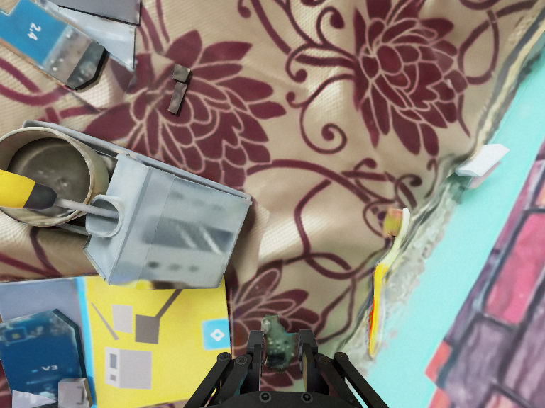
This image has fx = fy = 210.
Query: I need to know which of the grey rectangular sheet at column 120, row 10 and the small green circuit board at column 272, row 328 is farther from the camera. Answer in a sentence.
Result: The grey rectangular sheet, it's more distant.
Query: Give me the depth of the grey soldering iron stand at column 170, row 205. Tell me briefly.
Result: 12.4 cm from the camera.
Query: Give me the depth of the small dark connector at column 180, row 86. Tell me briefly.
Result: About 18.0 cm.
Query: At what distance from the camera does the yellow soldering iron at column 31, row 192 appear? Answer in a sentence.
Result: It's 9.9 cm away.
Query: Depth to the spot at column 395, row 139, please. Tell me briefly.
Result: Roughly 20.5 cm from the viewpoint.
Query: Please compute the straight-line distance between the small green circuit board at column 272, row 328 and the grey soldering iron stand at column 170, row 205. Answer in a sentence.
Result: The distance is about 10.0 cm.
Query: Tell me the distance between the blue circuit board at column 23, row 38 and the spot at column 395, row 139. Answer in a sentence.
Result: The distance is about 31.5 cm.
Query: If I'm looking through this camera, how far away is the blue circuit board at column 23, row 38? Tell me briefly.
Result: 16.0 cm from the camera.
